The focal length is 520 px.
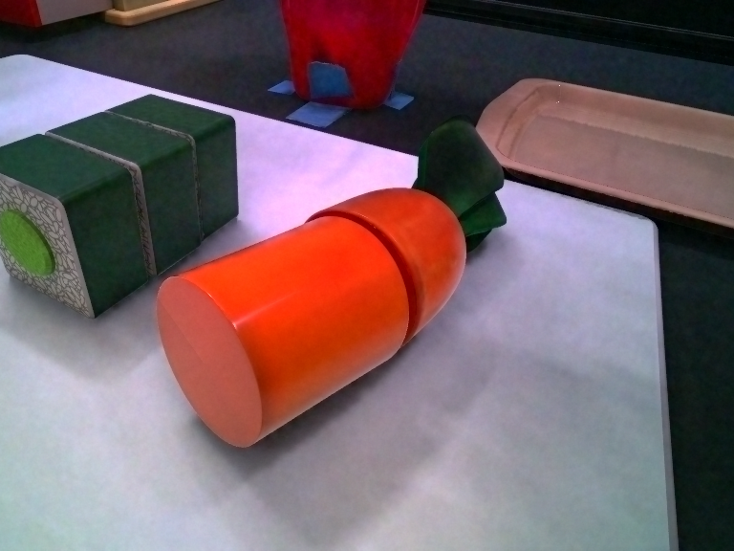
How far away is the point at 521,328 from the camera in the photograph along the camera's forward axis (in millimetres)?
155

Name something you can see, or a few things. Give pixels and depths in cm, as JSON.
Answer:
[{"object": "sushi roll", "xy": [78, 248], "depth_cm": 12.1}]

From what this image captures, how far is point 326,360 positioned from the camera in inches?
3.80

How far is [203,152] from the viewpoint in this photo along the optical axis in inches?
6.00

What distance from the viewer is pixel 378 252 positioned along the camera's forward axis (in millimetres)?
109

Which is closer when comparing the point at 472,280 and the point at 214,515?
the point at 214,515

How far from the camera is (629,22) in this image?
1.606 feet

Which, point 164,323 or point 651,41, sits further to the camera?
point 651,41

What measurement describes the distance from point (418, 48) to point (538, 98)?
136mm

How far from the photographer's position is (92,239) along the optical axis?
0.124 metres

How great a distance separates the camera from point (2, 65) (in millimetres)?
283

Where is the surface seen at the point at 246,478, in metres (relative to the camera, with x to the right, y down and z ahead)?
(-0.025, 0.042, 0.107)

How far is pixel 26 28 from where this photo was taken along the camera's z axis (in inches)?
14.41

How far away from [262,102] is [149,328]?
0.194 m

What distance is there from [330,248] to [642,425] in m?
0.090

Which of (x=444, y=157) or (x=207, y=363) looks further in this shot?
(x=444, y=157)

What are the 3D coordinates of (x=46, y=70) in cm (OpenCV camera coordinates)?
(-18.4, -11.8, 28.4)

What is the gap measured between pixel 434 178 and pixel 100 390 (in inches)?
4.12
